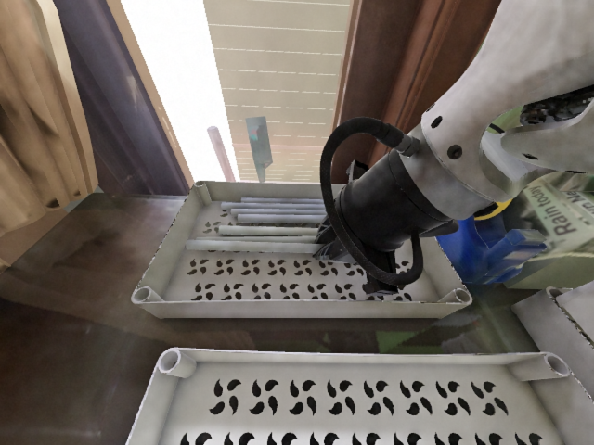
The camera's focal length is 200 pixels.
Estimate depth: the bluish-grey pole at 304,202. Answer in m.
0.352 m
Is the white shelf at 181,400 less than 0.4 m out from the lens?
yes
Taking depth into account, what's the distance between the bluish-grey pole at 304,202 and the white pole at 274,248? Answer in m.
0.120 m
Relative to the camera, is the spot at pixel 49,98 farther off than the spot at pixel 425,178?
yes
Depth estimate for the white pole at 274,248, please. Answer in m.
0.265 m
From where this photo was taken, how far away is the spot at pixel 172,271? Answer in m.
0.264 m
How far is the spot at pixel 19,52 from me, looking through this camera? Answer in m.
0.180 m
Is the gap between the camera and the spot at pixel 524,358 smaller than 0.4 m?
yes
